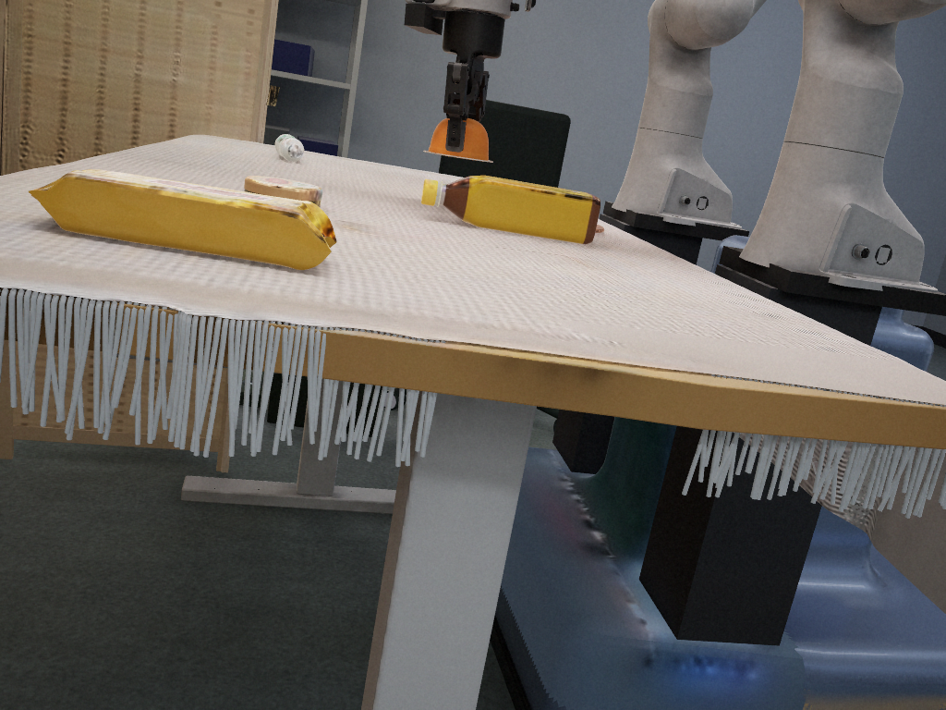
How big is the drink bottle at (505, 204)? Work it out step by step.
Physical size: about 18.9 cm
Edges: (437, 193), (597, 220)
Apparent size = sqrt((597 - 437)^2 + (220 - 193)^2) = 162 px
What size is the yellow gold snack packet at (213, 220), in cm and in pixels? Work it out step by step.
Physical size: about 20.0 cm
Edges: (31, 190), (337, 241)
Apparent size = sqrt((337 - 31)^2 + (241 - 190)^2) = 310 px
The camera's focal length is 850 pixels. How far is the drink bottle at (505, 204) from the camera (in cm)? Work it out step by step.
Distance = focal length * physical size / apparent size = 850 * 18.9 / 162 = 99.2 cm
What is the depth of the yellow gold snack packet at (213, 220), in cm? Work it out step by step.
Distance = focal length * physical size / apparent size = 850 * 20.0 / 310 = 54.8 cm
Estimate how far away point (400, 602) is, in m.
0.61
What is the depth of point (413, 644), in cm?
62.3
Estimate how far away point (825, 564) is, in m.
1.26
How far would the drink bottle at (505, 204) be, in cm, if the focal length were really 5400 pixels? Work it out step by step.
Distance = focal length * physical size / apparent size = 5400 * 18.9 / 162 = 630.0 cm
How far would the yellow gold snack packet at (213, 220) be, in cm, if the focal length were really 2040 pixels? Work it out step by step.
Distance = focal length * physical size / apparent size = 2040 * 20.0 / 310 = 131.6 cm
